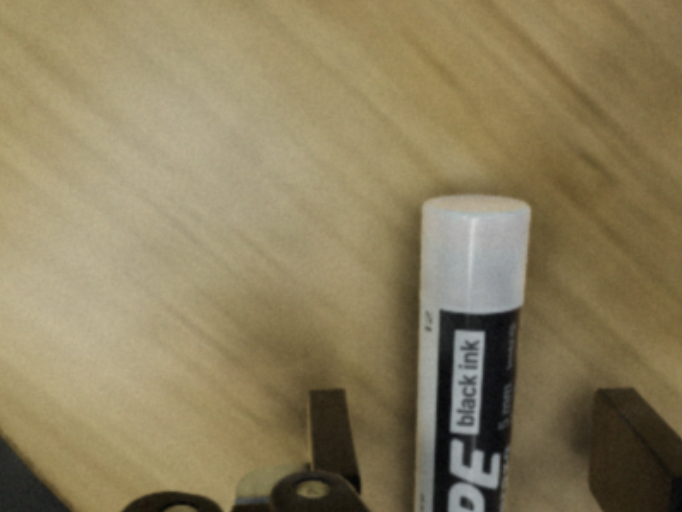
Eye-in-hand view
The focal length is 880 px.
Question: Let me know whether the marker near column 481, row 361 is farther from the camera than 10 cm. True or false?
Answer: True.

Question: what depth is the spot at column 500, row 170 at
Give it in cm. Number only.
Answer: 16

Question: What's the depth of the spot at column 641, row 177 in this frame (cm)? Number only.
Answer: 16

Question: depth of the spot at column 361, row 354
Give it in cm. Number only.
Answer: 17

Question: Does the gap between the lens and the spot at column 59, row 67 exceed 20 cm? True or false?
Answer: False.

